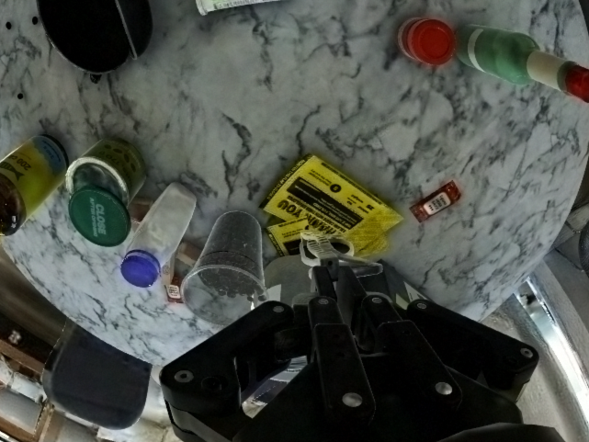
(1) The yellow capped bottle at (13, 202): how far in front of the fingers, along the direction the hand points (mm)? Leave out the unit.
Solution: 111
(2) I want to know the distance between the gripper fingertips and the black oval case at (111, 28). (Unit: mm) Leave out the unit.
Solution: 334
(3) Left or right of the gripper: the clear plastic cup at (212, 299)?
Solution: left
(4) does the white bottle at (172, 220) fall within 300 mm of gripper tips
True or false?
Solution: true
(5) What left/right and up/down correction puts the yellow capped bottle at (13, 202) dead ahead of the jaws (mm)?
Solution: 311 left / 37 up
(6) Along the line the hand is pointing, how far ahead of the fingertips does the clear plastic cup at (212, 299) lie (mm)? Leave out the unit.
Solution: 184
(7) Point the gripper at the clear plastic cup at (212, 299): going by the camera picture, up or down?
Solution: down
